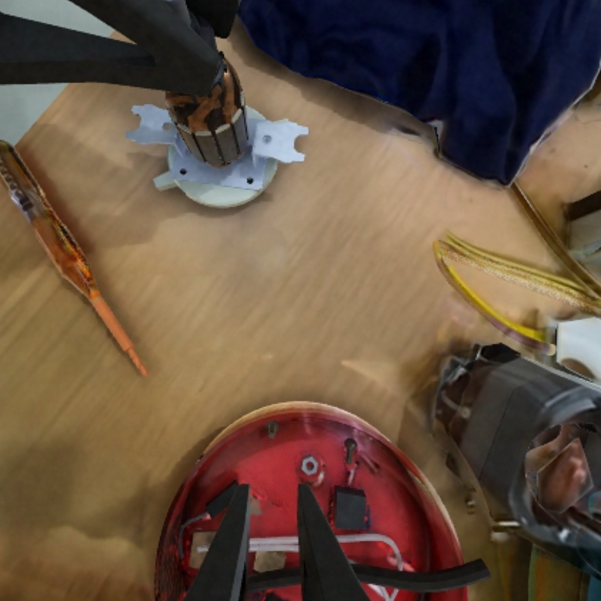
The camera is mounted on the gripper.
How far from the orange screwdriver seen at (x=33, y=194) is the red lid seen at (x=417, y=501)?
Approximately 223 mm
How far back from the lens is the red lid seen at (x=417, y=501)?
Approximately 118 mm
which is deeper the orange screwdriver seen at (x=33, y=194) or the grey motor stator
The orange screwdriver
Find the true width of the dark grey block seen at (x=354, y=511).
Approximately 13 mm
